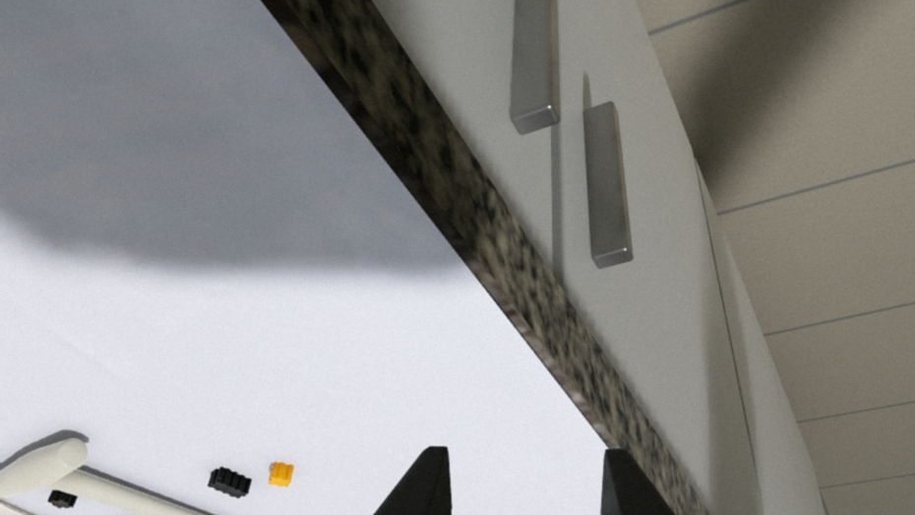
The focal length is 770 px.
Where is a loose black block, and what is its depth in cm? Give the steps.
Location: (232, 485)
Endpoints: (210, 474), (248, 490)
Size in the image = √((248 − 210)² + (490 − 474)²) = 41 px
Real size ≈ 1.4 cm
Distance = focal length × real size ÷ size in the image = 770 × 1.4 ÷ 41 = 26.3 cm
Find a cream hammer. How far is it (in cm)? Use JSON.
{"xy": [17, 477], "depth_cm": 25.6}
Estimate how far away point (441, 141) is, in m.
0.18
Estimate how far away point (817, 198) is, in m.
1.31
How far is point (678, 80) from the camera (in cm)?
114.0
